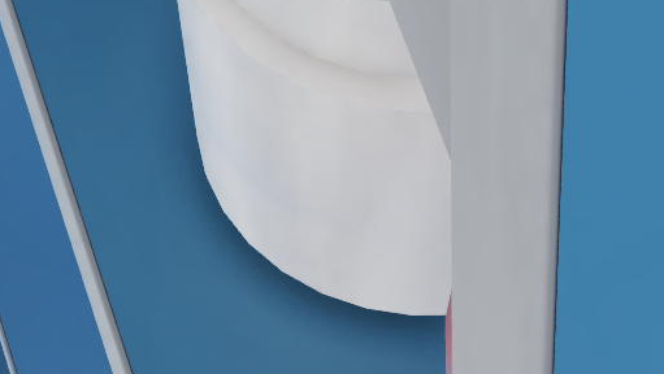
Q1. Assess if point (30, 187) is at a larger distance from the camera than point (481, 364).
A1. yes

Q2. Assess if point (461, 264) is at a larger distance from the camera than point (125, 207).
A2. no

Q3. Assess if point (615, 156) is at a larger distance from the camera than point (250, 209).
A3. no

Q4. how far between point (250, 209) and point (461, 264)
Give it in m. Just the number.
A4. 0.260

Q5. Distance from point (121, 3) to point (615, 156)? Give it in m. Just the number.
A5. 0.327

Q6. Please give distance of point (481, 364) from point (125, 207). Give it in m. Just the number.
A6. 0.278

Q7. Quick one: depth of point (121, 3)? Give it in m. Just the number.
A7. 0.509

